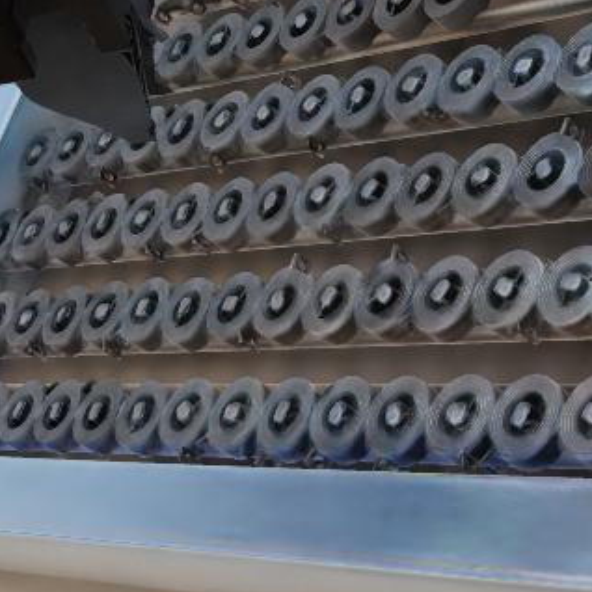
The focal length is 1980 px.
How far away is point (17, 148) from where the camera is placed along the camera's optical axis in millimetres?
713

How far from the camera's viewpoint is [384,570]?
0.45 meters

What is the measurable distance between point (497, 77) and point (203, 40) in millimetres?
156

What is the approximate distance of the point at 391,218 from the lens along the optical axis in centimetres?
54.2

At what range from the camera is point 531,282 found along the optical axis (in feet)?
1.58

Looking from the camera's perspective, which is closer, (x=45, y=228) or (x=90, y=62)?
(x=90, y=62)

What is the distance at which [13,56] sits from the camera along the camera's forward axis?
1.148 ft

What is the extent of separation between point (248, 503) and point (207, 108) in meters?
0.18

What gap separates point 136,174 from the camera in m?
0.67

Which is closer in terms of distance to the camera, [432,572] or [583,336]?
[432,572]

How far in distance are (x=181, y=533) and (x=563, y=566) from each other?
0.433 ft

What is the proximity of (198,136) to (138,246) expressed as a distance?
41 millimetres

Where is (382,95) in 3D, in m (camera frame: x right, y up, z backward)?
(0.025, 0.058, -0.568)

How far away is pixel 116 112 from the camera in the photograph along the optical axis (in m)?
0.44

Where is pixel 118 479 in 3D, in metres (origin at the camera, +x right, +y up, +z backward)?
(-0.049, -0.050, -0.546)

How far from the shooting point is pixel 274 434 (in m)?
0.52

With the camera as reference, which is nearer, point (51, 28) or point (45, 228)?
point (51, 28)
